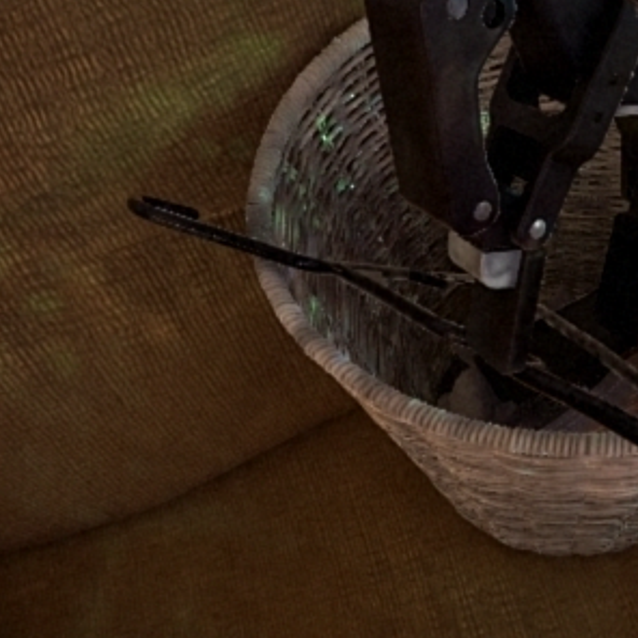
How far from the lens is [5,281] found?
0.46 meters

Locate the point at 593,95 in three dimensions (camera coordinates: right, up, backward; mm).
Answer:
(64, 52, -195)

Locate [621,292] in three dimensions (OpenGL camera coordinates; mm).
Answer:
(93, 8, -254)

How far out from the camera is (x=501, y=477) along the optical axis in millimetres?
369

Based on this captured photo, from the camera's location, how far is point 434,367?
60.6 cm

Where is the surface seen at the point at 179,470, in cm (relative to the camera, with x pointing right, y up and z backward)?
(-8.9, -10.0, -58.1)

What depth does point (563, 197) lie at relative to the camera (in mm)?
210

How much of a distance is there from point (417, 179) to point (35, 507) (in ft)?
1.42

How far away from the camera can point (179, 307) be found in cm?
49.5

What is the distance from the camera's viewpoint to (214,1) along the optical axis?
42.0cm

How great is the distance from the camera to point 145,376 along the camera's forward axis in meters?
0.51

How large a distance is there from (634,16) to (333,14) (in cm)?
27.3

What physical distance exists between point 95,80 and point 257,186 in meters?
0.10

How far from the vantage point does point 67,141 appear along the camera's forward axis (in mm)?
430

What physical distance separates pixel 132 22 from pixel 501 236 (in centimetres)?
26.6

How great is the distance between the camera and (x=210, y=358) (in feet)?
1.70
